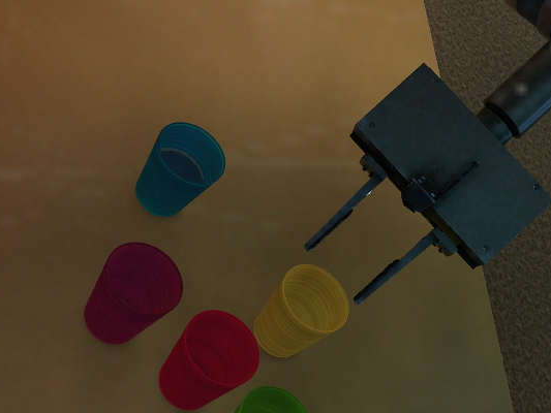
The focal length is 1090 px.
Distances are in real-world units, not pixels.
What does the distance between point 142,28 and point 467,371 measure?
54.8cm

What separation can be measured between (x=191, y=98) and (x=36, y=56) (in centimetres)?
18.5

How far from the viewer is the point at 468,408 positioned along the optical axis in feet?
3.980

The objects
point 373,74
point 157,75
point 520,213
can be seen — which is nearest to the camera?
point 520,213

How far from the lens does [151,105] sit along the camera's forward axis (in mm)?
1222

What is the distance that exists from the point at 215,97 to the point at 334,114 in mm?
172

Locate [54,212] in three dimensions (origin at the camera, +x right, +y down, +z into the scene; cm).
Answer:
(-21.7, 0.6, 107.6)

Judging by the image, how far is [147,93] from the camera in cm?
123.0

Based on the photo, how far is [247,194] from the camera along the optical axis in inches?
48.11

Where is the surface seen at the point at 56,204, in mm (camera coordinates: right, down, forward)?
(-217, -2, 1082)

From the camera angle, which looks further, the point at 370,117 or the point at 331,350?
the point at 331,350

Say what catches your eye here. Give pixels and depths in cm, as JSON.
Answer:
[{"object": "pink plastic cup", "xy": [215, 357], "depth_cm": 104.3}, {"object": "yellow plastic cup", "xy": [310, 319], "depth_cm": 113.0}, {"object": "purple plastic cup", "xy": [143, 277], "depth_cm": 103.2}, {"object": "blue plastic cup", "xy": [160, 186], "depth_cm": 109.5}]

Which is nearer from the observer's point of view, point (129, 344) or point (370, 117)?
point (370, 117)

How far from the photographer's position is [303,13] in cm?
145.7

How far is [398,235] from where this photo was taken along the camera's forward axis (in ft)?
4.301

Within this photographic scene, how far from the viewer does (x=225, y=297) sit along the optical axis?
112.6 centimetres

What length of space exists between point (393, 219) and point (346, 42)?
0.283 m

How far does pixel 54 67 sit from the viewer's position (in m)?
1.180
